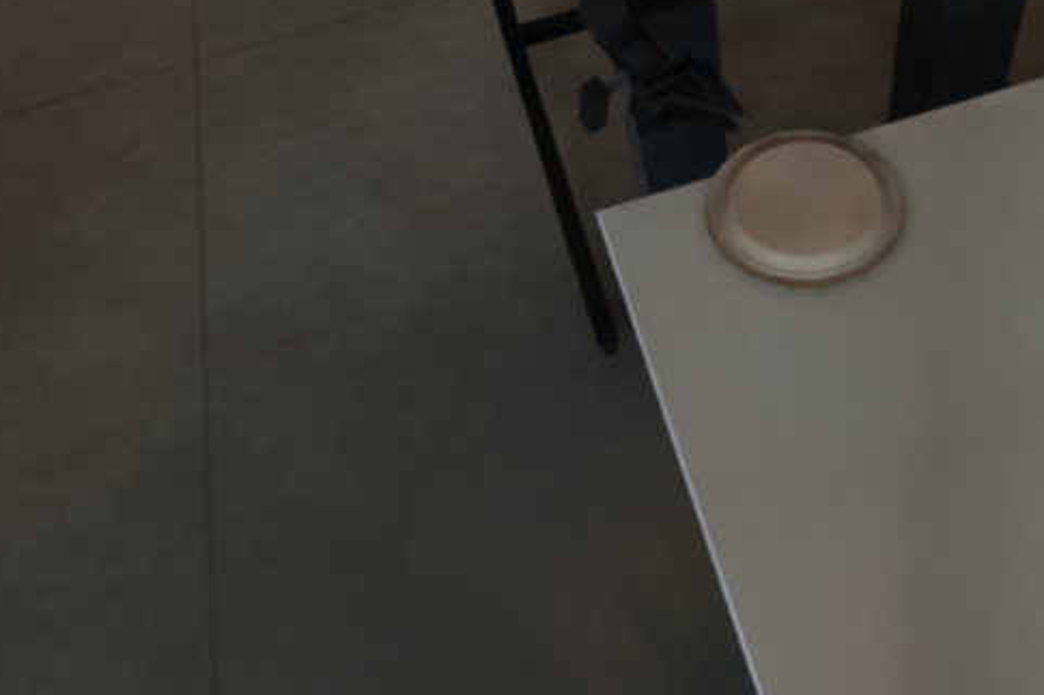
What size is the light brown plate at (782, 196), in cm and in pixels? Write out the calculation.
True span ≈ 23.0 cm
Edges: (703, 207), (905, 207)
Apparent span = 905 - 703 = 202 px
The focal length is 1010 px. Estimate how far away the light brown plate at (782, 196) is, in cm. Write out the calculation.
Depth = focal length × true span / apparent span = 1010 × 23.0 / 202 = 115.0 cm
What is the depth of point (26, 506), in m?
1.91
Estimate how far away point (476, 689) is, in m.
1.63
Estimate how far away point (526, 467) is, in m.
1.84
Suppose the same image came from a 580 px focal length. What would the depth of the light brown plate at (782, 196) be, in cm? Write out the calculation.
Depth = focal length × true span / apparent span = 580 × 23.0 / 202 = 66.0 cm
